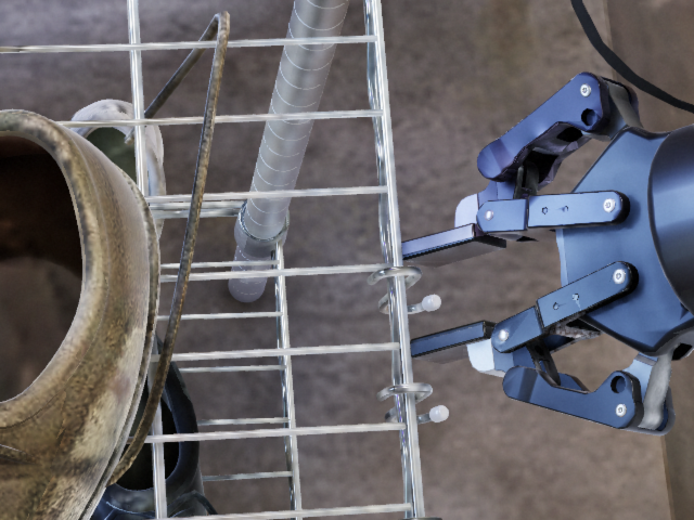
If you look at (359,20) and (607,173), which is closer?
(607,173)

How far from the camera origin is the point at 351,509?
84.9 centimetres

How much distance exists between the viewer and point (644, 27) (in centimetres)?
154.5

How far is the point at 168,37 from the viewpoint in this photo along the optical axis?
4.919 ft

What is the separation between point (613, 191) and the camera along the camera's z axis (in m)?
0.845

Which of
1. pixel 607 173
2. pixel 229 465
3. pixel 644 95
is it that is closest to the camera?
pixel 607 173

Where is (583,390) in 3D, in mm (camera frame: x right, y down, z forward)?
(87, 48, 871)

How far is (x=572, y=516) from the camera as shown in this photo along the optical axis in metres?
1.450

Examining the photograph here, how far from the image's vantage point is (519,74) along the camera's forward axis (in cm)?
151.9

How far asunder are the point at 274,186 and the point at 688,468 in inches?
15.42

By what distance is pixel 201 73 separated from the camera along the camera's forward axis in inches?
58.89

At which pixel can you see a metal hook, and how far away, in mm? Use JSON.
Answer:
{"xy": [387, 272], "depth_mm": 871}

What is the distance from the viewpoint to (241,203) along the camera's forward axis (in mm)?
1325

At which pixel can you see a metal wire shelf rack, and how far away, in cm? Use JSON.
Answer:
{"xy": [260, 217], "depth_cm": 128.1}

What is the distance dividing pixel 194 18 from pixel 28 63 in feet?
0.358

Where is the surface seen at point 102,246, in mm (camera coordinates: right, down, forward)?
(-80, -4, 775)

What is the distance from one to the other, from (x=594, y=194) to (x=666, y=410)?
3.21 inches

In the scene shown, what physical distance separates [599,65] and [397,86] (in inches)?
5.24

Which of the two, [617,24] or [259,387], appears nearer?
[259,387]
